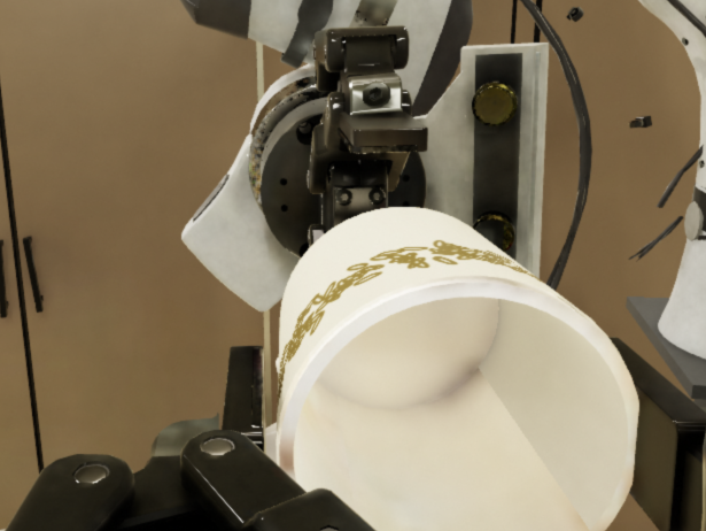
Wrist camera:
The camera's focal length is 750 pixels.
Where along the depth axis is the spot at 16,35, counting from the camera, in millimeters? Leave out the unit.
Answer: 1140
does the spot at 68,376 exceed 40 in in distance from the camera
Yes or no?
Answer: Yes
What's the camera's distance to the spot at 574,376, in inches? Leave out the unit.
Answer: 6.5
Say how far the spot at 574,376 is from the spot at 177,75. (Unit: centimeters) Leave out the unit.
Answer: 117.9
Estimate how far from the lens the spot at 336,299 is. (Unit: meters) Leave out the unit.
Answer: 0.144
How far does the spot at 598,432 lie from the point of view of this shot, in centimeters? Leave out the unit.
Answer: 15.6
